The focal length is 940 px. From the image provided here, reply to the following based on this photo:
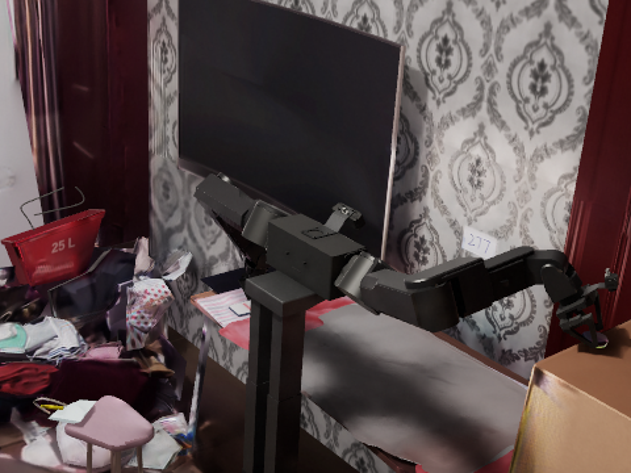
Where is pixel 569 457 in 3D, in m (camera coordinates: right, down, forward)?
(0.506, 0.440, 1.853)

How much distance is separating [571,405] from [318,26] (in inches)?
65.72

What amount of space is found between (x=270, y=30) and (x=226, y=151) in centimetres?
56.1

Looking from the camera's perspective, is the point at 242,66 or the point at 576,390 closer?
the point at 576,390

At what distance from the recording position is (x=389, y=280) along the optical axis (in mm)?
1980

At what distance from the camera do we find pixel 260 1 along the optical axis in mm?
3278

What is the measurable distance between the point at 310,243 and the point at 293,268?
0.322ft

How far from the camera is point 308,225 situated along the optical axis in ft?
7.744

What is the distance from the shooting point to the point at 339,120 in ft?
10.012

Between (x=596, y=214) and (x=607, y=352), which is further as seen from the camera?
(x=596, y=214)

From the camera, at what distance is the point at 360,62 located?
2.900 meters

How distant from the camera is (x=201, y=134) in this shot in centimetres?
371.6

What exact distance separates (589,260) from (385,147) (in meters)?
0.720

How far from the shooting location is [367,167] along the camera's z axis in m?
2.962

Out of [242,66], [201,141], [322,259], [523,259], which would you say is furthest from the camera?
[201,141]

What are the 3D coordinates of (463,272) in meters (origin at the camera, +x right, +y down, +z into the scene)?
(0.291, 0.071, 1.837)

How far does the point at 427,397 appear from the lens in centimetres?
260.0

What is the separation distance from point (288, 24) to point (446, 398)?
138.9 cm

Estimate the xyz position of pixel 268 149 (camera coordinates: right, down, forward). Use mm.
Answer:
(-171, -320, 3427)

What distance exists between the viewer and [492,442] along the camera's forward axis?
95.26 inches

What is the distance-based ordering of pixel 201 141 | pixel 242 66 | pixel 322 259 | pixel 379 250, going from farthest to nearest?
pixel 201 141
pixel 242 66
pixel 379 250
pixel 322 259

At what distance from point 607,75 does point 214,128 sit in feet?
5.708

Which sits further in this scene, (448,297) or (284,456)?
(284,456)
